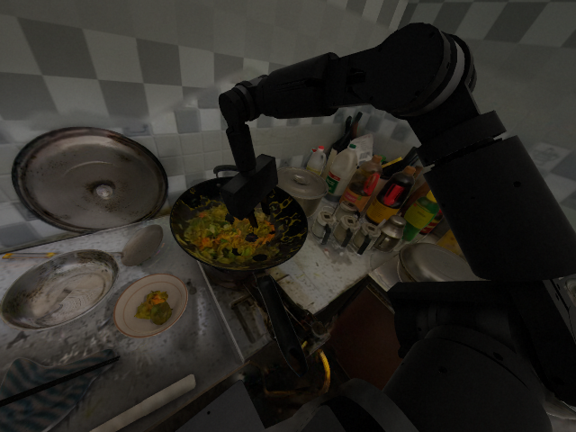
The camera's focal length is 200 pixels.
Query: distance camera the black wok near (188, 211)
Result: 54 cm, roughly.
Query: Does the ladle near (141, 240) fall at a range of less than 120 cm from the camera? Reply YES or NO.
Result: YES
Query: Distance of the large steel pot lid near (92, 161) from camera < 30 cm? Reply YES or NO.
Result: NO
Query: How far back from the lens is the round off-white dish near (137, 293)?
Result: The depth is 49 cm.
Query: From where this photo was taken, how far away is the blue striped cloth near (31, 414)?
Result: Its depth is about 31 cm.
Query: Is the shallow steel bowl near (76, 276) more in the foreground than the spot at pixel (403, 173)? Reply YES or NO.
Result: YES
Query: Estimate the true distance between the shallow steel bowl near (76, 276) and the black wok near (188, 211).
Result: Looks like 38 cm.
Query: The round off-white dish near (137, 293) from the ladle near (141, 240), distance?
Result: That's roughly 21 cm.
